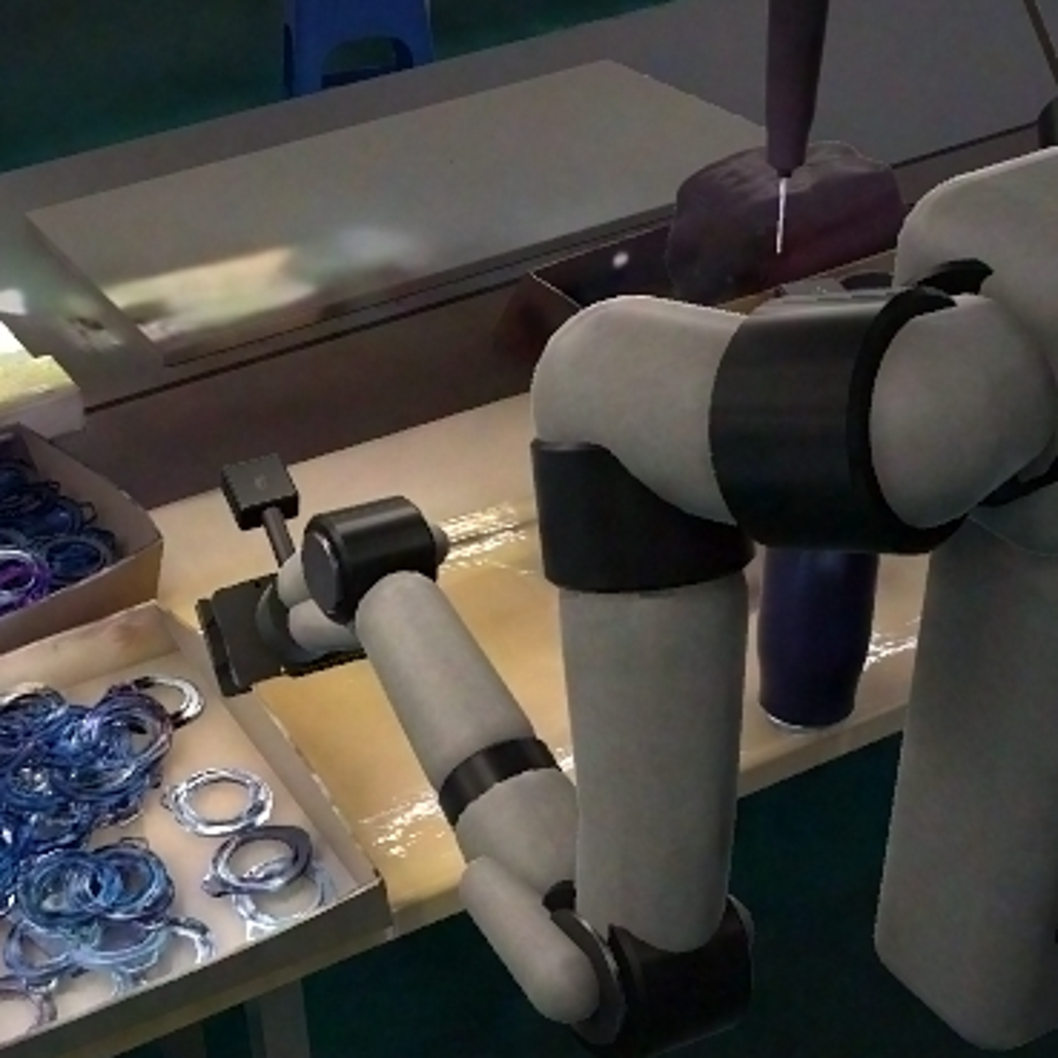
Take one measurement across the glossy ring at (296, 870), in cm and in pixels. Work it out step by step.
True size ≈ 7.2 cm
Opposite edges: (209, 863), (312, 856)
Size in the image = √((312 − 209)² + (863 − 856)²) = 103 px
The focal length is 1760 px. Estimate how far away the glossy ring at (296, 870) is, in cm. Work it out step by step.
Depth = focal length × true size / size in the image = 1760 × 7.2 / 103 = 123.0 cm
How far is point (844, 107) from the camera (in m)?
2.28
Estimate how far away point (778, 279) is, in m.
1.72
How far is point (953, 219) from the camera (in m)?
0.66
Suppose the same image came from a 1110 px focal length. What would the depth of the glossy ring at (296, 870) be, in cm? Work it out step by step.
Depth = focal length × true size / size in the image = 1110 × 7.2 / 103 = 77.6 cm
